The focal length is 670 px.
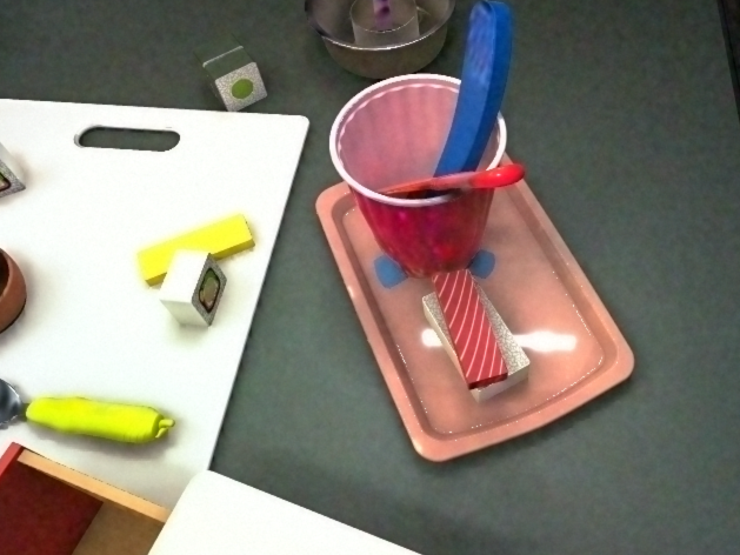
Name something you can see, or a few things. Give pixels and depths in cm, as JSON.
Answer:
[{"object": "blue utensil", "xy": [490, 87], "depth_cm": 36.0}, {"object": "short handled cylinder", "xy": [387, 8], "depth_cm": 52.6}]

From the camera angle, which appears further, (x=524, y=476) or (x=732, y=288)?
(x=732, y=288)

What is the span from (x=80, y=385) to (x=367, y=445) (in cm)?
18.5

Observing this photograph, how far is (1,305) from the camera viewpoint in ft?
1.50

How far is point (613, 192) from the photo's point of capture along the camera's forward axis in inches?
18.69

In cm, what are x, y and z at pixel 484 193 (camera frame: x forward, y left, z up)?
(37.4, -6.5, 4.7)

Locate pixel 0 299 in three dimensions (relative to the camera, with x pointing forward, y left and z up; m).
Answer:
(0.456, 0.227, -0.013)

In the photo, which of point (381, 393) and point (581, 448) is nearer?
point (581, 448)

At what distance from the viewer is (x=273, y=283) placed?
47.6cm

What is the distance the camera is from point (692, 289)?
426 mm

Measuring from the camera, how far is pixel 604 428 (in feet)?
1.28

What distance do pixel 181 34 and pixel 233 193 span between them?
201 millimetres

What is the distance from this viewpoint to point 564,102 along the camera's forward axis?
0.53 meters

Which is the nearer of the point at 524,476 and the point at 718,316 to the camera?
the point at 524,476

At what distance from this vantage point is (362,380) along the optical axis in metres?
0.43

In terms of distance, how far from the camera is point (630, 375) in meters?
0.39

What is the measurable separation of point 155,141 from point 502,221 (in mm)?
285

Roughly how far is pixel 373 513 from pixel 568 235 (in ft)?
0.74
